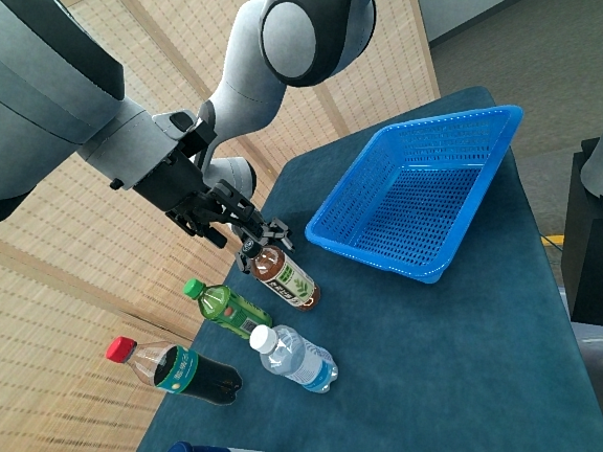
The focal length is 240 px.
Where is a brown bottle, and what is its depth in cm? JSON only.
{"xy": [272, 269], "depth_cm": 40.1}
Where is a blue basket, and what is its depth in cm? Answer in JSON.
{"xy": [500, 135], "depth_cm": 36.2}
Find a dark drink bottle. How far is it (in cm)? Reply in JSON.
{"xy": [170, 377], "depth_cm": 36.3}
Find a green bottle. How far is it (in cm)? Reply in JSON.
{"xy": [229, 314], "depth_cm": 43.6}
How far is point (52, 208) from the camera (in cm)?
85.4
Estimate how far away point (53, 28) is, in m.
0.147
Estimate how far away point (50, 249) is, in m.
0.850
